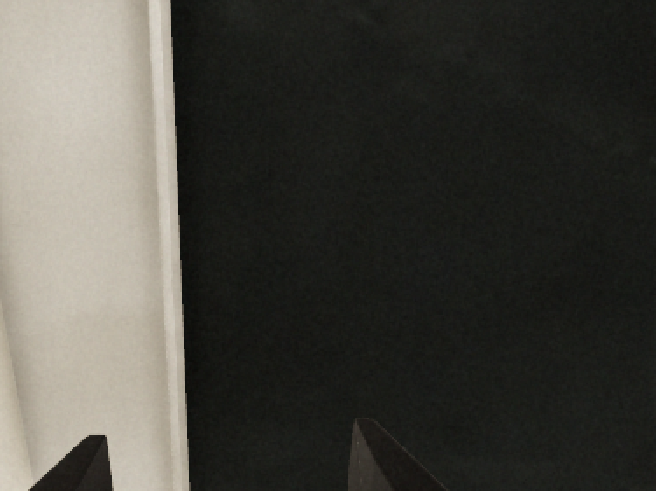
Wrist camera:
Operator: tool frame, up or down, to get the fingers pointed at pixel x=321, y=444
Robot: Down.
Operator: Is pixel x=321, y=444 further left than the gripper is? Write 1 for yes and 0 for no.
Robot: 0
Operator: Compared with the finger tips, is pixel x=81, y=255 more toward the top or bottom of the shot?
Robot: Top.
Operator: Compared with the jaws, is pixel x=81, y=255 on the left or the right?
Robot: Left.
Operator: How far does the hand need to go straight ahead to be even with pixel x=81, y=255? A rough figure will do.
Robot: About 11 cm.
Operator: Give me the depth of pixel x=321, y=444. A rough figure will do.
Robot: About 25 cm.
